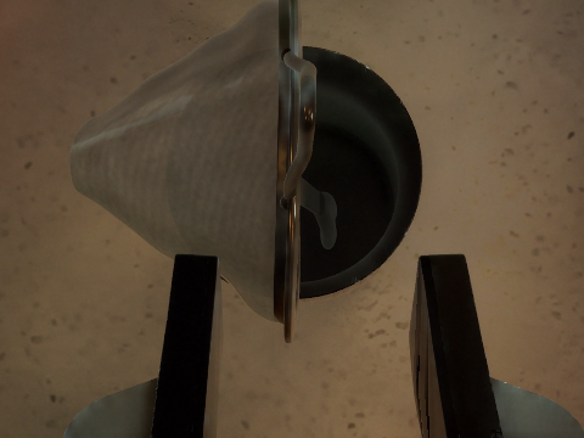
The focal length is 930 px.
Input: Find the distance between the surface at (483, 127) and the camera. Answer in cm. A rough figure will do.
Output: 44 cm.
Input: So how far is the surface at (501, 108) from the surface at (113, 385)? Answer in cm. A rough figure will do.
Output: 23 cm.
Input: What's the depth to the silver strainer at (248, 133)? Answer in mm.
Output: 215 mm.
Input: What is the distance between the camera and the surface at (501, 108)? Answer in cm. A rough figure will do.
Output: 45 cm.
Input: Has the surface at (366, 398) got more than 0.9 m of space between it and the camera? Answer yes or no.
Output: No.
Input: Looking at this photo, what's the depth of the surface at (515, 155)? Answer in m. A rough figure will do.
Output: 0.44 m.
